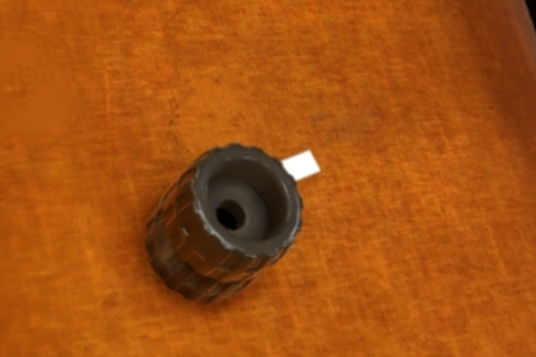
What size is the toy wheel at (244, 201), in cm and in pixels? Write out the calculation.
Physical span ≈ 6.4 cm
Edges: (185, 260), (282, 164)
Apparent span = √((282 − 185)² + (260 − 164)²) = 136 px
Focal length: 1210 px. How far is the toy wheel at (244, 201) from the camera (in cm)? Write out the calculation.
Distance from the camera = focal length × physical span ÷ apparent span = 1210 × 6.4 ÷ 136 = 56.9 cm
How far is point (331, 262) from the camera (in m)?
0.635
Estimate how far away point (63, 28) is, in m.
0.628
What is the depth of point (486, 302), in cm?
66.5
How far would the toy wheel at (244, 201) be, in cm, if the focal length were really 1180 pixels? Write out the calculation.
Distance from the camera = focal length × physical span ÷ apparent span = 1180 × 6.4 ÷ 136 = 55.5 cm
